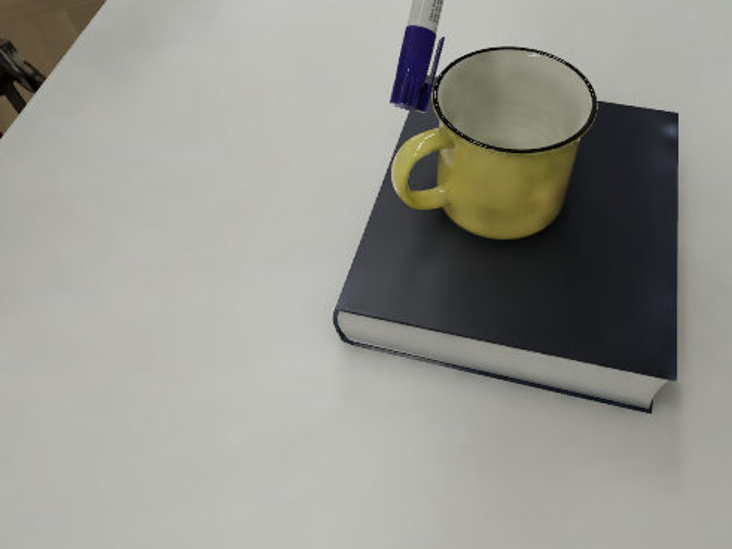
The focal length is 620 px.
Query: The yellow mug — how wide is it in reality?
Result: Roughly 92 mm.
